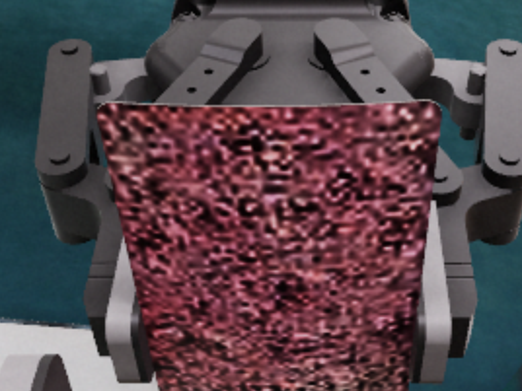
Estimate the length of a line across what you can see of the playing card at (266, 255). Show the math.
True span ≈ 5.7 cm
Opposite edges: (128, 256), (424, 254)
Span in the image = √((424 − 128)² + (256 − 254)²) = 296 px
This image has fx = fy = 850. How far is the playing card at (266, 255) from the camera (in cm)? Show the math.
Depth = focal length × true span ÷ span in the image = 850 × 5.7 ÷ 296 = 16.4 cm
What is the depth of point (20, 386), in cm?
11.6
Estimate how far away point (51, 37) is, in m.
0.592
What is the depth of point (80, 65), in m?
0.234
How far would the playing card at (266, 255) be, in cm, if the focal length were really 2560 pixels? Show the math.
Depth = focal length × true span ÷ span in the image = 2560 × 5.7 ÷ 296 = 49.3 cm
